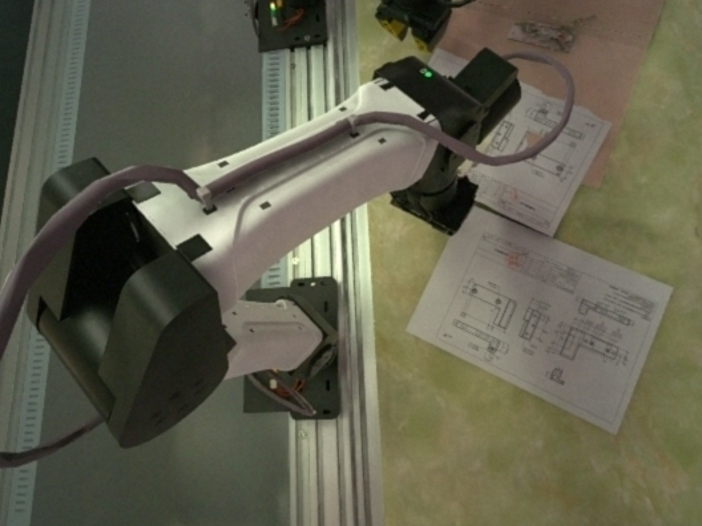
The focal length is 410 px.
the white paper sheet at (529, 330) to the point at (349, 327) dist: 26.1 cm
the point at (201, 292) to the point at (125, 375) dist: 5.6 cm
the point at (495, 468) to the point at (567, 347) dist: 18.6 cm
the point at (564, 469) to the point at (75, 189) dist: 59.1 cm
